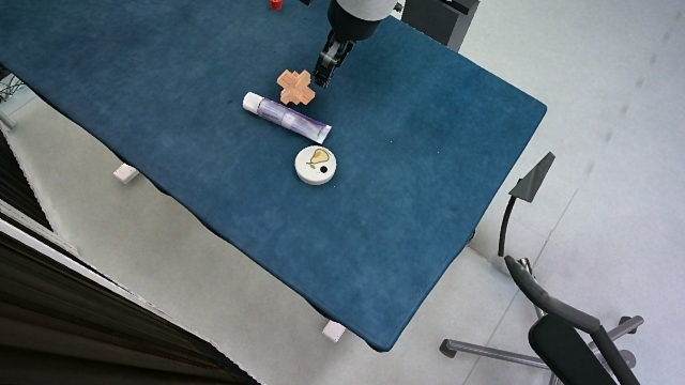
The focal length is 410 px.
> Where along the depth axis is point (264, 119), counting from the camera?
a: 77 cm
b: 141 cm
a
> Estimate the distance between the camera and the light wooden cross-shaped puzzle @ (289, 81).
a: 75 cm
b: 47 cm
a
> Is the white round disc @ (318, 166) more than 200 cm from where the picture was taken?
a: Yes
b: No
b
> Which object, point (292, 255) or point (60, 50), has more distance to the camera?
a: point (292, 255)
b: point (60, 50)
b
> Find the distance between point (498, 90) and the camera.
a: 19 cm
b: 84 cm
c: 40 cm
b
